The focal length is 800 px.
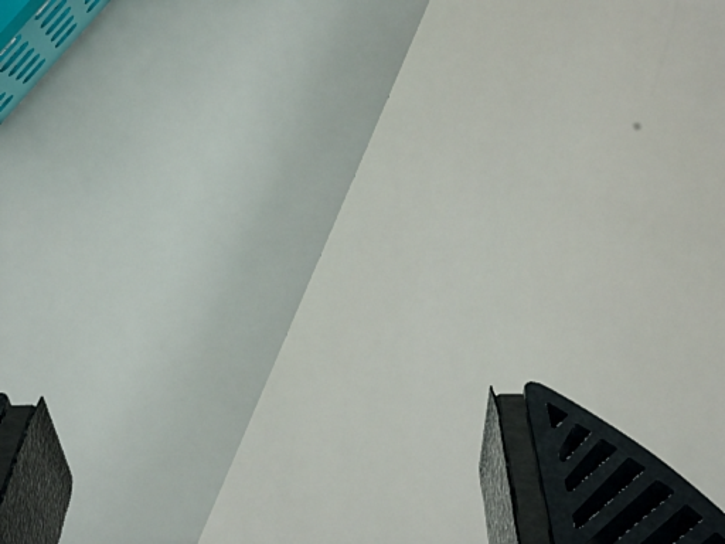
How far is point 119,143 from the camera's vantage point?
48.9 cm

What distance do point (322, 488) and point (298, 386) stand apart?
0.05 meters

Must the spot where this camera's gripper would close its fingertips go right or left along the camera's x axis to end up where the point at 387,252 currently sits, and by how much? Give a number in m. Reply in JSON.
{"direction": "right", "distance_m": 0.025}

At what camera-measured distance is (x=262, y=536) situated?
378 millimetres

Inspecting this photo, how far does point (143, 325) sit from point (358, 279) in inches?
6.52

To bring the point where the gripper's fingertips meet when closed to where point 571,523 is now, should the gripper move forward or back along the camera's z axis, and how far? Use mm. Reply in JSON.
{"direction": "back", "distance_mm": 24}

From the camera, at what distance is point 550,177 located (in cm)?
40.2

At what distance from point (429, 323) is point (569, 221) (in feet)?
0.29

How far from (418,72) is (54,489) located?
32.0cm

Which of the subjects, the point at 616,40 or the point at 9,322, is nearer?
the point at 616,40

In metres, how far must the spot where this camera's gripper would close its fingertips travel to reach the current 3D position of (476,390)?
0.29

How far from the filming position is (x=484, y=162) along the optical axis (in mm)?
399

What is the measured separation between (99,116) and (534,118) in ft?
0.86

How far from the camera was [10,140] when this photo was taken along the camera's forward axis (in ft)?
1.58

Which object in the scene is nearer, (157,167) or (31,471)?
(31,471)

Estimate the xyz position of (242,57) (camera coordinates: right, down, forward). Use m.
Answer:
(-0.075, -0.135, 0.500)

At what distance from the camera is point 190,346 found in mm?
488

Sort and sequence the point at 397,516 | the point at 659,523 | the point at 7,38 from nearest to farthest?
the point at 659,523 < the point at 7,38 < the point at 397,516

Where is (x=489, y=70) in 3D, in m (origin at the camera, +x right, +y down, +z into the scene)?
(0.064, -0.102, 0.401)

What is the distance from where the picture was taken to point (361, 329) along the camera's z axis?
0.39m

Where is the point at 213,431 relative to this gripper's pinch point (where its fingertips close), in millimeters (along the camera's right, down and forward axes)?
(-79, 73, 370)

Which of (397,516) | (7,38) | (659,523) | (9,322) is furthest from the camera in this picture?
(9,322)

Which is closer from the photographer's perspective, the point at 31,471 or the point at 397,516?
the point at 31,471

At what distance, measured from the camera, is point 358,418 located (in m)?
0.39

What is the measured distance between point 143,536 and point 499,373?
0.24 metres

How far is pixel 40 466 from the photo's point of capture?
0.11 meters

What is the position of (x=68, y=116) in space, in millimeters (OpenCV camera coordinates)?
(-179, -95, 486)
